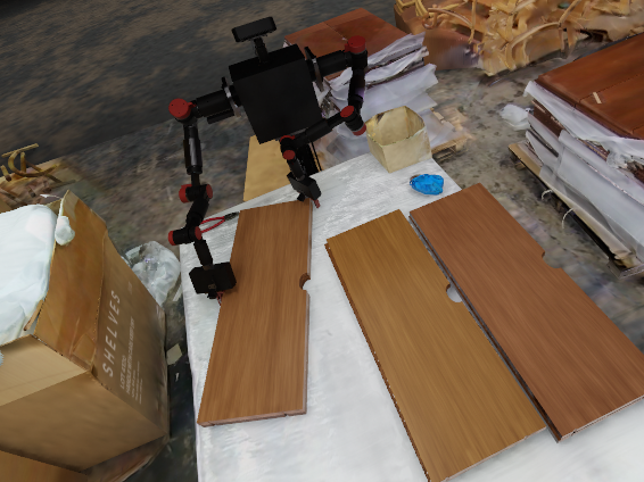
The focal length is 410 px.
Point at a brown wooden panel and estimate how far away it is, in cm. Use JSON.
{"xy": [476, 229], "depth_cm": 148.8}
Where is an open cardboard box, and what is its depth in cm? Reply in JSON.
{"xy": [405, 143], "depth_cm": 175.7}
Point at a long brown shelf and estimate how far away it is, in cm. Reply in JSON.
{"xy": [270, 347], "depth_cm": 130.8}
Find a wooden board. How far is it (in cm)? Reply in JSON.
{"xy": [451, 280], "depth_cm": 138.8}
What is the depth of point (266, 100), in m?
1.627
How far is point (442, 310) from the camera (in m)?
1.286
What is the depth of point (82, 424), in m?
1.647
